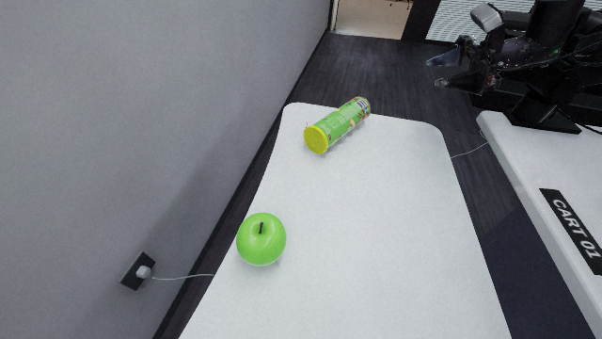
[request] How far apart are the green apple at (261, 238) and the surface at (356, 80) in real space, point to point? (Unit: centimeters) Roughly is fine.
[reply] 226 cm.
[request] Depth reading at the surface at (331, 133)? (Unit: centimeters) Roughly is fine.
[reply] 52 cm.
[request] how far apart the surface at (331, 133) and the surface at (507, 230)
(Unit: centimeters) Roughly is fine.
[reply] 55 cm.
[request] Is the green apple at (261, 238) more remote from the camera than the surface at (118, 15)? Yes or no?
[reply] No.
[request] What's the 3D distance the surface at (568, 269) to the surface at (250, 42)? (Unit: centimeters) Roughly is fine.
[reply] 118 cm.
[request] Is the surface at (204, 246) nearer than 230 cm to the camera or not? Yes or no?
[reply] Yes.
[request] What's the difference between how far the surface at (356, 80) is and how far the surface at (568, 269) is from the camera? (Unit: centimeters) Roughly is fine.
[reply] 193 cm.
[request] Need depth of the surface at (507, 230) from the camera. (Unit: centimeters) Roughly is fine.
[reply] 59 cm.
